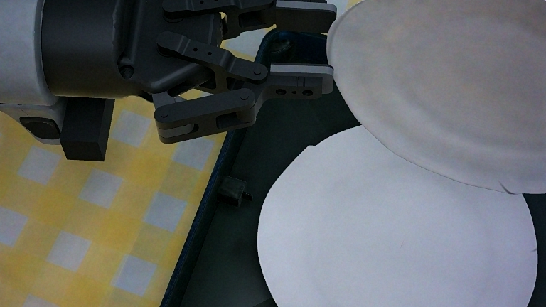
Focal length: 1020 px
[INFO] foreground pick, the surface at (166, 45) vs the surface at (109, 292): The surface at (166, 45).
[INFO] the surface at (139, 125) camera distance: 82 centimeters.
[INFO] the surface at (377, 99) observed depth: 65 centimeters.
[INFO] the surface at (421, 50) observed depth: 60 centimeters.
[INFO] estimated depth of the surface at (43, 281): 77 centimeters.
